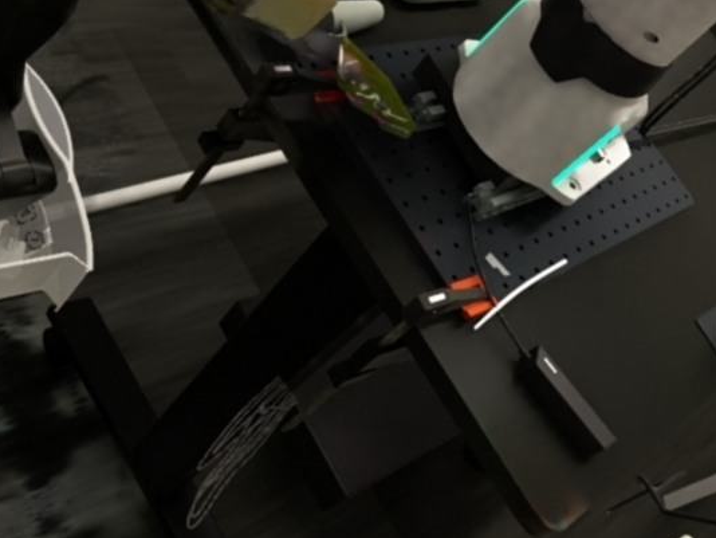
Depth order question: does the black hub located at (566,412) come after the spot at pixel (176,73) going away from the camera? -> No.
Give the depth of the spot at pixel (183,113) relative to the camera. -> 1.81 meters.
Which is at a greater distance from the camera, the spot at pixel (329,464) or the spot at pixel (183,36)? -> The spot at pixel (183,36).
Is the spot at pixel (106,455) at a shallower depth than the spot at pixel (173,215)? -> Yes.
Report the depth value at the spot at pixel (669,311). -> 0.83 meters.
